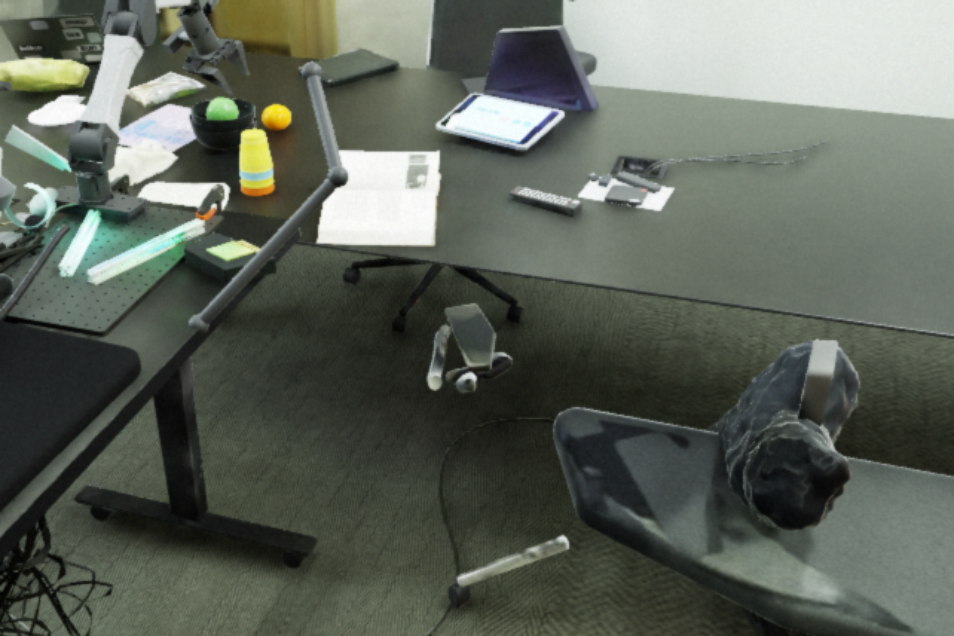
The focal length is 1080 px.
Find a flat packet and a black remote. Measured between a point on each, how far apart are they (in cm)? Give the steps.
Flat packet: pixel (159, 92), depth ~ 308.7 cm
Black remote: pixel (532, 196), depth ~ 245.7 cm
Difference in the image plane ~ 105.2 cm
Depth difference = 308.7 - 245.7 = 63.0 cm
Distance = sqrt(difference in the image plane**2 + depth difference**2) = sqrt(105.2**2 + 63.0**2) = 122.6 cm
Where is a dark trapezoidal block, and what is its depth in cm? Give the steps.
Position in the image: (553, 61)
Opposite edges: (491, 54), (585, 72)
Size in the image = sqrt((585 - 491)**2 + (72 - 54)**2) = 96 px
Actual size ~ 26.1 cm
Depth = focal length * actual size / size in the image = 1080 * 26.1 / 96 = 293.6 cm
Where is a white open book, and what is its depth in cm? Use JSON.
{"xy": [376, 185], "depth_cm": 244.3}
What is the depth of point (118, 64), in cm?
212.9
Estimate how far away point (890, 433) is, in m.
2.927
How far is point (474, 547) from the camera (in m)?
2.553
